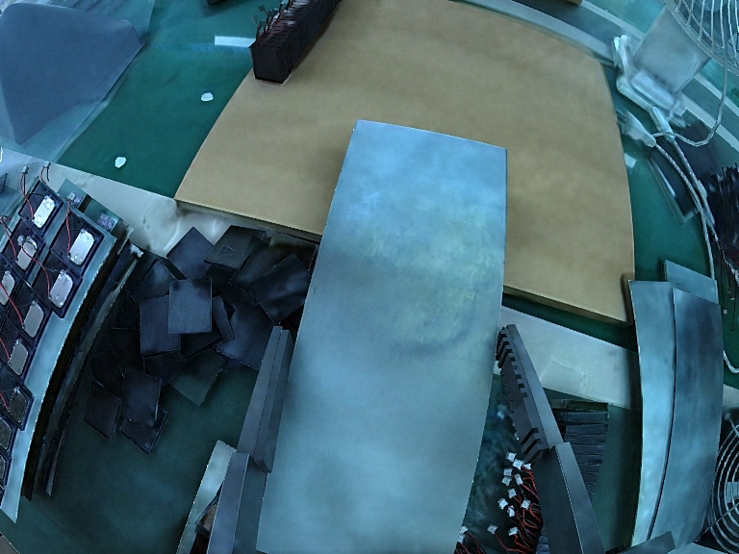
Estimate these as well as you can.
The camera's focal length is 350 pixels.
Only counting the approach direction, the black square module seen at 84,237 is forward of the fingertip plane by 2.7 cm.
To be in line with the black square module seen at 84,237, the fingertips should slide 15.5 cm to the left.
